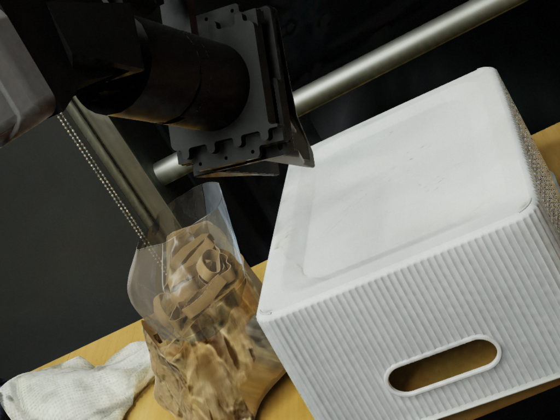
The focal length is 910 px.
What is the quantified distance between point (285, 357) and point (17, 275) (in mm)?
685

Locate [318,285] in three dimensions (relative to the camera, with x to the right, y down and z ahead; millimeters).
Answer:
(34, 68, 812)

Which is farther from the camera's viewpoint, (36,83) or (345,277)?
(345,277)

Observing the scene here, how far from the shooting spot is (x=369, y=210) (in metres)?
0.899

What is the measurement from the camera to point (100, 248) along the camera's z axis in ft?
4.451

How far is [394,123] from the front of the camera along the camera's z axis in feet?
3.449

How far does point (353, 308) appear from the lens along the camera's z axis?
0.794 meters

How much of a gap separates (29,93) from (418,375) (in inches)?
23.55

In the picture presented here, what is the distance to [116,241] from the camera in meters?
1.352

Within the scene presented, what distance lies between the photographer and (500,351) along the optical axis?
2.601 feet

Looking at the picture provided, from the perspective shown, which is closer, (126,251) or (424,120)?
(424,120)

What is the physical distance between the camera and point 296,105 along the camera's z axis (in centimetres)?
128.7

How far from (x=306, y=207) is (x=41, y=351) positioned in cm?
65.4

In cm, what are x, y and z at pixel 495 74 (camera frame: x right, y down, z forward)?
(24.0, -15.1, 101.4)

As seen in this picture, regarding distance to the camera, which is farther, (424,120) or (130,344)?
(130,344)

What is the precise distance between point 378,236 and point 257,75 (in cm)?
31.5

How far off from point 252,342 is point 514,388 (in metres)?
0.283

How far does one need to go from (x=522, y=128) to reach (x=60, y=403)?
2.107ft

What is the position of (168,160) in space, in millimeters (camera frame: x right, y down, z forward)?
(-164, -73, 1338)

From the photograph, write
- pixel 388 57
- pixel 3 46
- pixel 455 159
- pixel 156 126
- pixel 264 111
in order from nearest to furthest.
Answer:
pixel 3 46 → pixel 264 111 → pixel 455 159 → pixel 388 57 → pixel 156 126

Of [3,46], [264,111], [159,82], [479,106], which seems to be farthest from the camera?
[479,106]

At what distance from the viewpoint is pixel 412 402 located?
83.1cm

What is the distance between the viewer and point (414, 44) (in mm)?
1245
